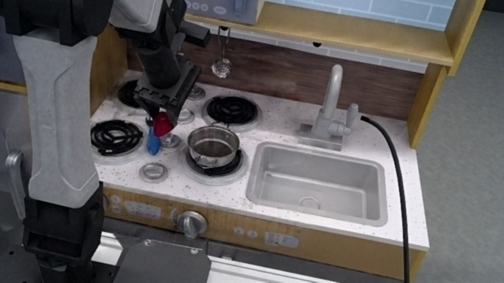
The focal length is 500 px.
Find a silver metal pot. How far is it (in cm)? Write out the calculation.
Position in the image: (210, 142)
Edge pixels: (190, 153), (237, 136)
Size in pixels = sqrt((237 - 190)**2 + (153 - 136)**2) = 50 px
Actual size ~ 9.8 cm
Depth = focal length * actual size / size in pixels = 500 * 9.8 / 50 = 98.0 cm
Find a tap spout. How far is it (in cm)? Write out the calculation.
Position in the image: (331, 104)
Edge pixels: (326, 117), (339, 64)
Size in pixels = sqrt((339 - 326)**2 + (117 - 64)**2) = 55 px
Actual size ~ 10.1 cm
Depth = focal length * actual size / size in pixels = 500 * 10.1 / 55 = 91.8 cm
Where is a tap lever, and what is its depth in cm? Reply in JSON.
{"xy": [352, 109], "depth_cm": 100.0}
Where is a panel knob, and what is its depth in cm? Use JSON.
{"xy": [195, 223], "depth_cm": 91.1}
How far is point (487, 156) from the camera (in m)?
2.133
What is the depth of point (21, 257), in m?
0.671
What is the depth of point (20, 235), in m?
1.043
